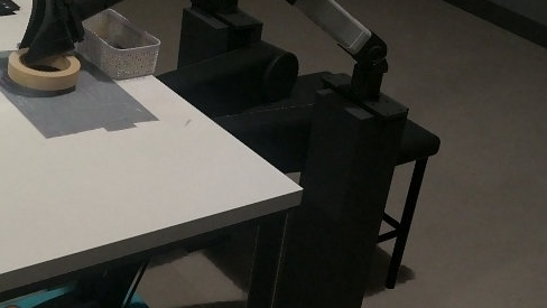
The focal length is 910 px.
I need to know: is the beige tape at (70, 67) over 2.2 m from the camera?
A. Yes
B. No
B.
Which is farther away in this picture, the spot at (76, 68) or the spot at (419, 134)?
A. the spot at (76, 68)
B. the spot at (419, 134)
B.
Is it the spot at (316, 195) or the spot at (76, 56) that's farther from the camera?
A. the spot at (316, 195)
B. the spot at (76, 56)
A.
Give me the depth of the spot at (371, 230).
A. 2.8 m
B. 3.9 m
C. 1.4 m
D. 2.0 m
D.
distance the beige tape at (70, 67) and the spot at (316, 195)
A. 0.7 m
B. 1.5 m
A.
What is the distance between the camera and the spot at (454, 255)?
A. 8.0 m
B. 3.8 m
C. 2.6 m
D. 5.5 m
C.
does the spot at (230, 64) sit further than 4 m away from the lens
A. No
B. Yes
A.
